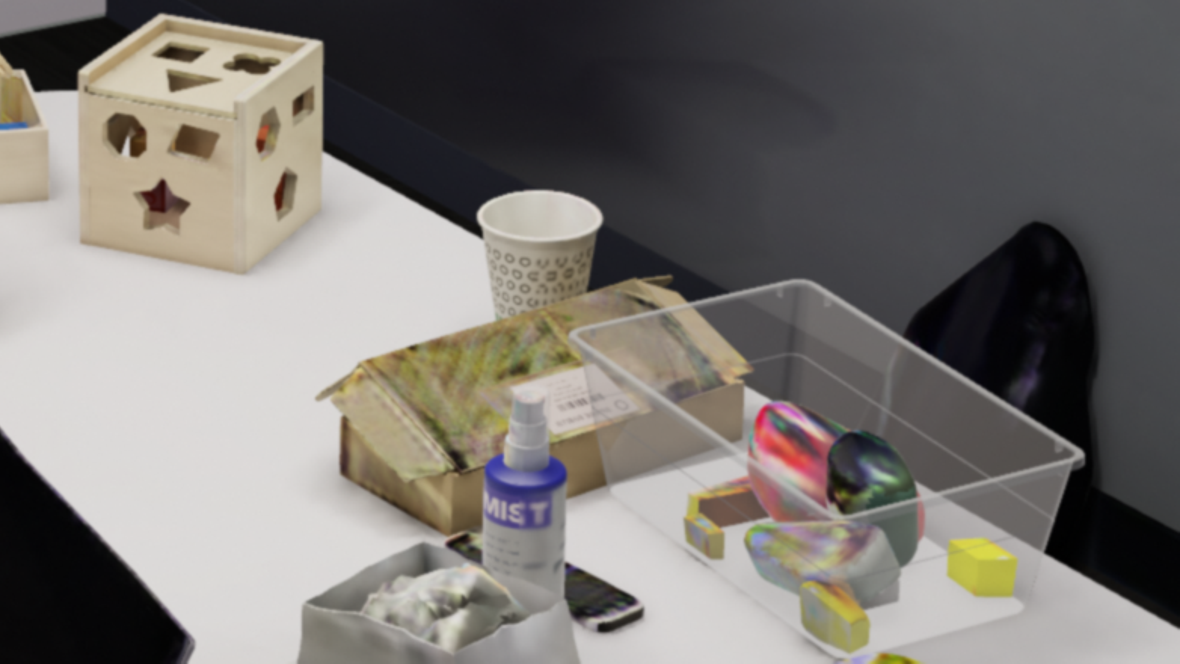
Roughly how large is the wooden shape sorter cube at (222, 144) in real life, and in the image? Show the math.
True size ≈ 19.4 cm
Edges: (78, 144), (322, 144)
Size in the image = 322 − 78 = 244 px
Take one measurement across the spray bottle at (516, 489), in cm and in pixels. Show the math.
True size ≈ 5.0 cm
Edges: (484, 489), (565, 491)
Size in the image = √((565 − 484)² + (491 − 489)²) = 81 px
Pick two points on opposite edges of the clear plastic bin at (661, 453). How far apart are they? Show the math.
True size ≈ 35.7 cm
Edges: (593, 324), (1029, 597)
Size in the image = √((1029 − 593)² + (597 − 324)²) = 514 px
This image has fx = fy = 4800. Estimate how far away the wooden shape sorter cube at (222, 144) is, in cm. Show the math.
Distance from the camera = focal length × true size ÷ size in the image = 4800 × 19.4 ÷ 244 = 381.6 cm
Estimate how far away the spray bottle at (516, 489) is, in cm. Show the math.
Distance from the camera = focal length × true size ÷ size in the image = 4800 × 5.0 ÷ 81 = 296.3 cm
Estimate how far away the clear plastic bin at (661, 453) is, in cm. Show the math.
Distance from the camera = focal length × true size ÷ size in the image = 4800 × 35.7 ÷ 514 = 333.4 cm
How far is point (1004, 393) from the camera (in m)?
4.684
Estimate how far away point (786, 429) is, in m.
3.213
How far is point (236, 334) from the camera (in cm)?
351.0
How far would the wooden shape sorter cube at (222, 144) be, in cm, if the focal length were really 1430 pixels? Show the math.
Distance from the camera = focal length × true size ÷ size in the image = 1430 × 19.4 ÷ 244 = 113.7 cm
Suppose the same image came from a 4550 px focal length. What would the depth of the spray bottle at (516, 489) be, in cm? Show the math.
Distance from the camera = focal length × true size ÷ size in the image = 4550 × 5.0 ÷ 81 = 280.9 cm
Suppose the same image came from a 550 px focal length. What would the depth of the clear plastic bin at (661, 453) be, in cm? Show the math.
Distance from the camera = focal length × true size ÷ size in the image = 550 × 35.7 ÷ 514 = 38.2 cm
